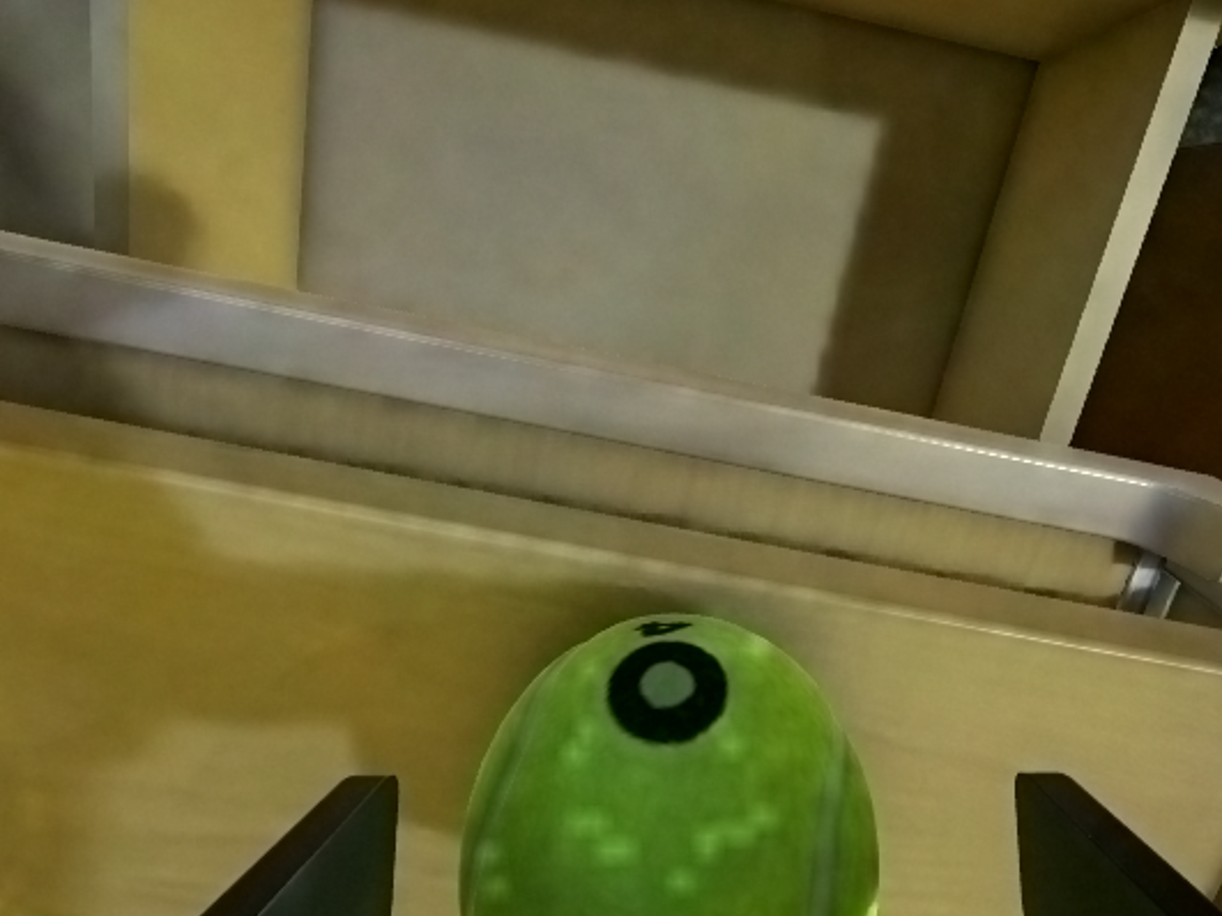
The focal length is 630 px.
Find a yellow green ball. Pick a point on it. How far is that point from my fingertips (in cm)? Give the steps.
Where the fingertips would meet: at (705, 791), depth ≈ 10.2 cm
Yellow green ball: at (647, 873), depth ≈ 7.6 cm
Ahead = object depth - fingertip depth = 7.6 - 10.2 = -2.6 cm
Right of the fingertips ≈ -0.7 cm
Down from the fingertips ≈ -0.7 cm
Straight-line distance = sqrt(ahead^2 + right^2 + down^2) = sqrt((-2.6)^2 + (-0.7)^2 + (-0.7)^2) = 2.8 cm
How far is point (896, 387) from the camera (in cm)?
30.7
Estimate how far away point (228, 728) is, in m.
0.141
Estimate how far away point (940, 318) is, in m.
0.299
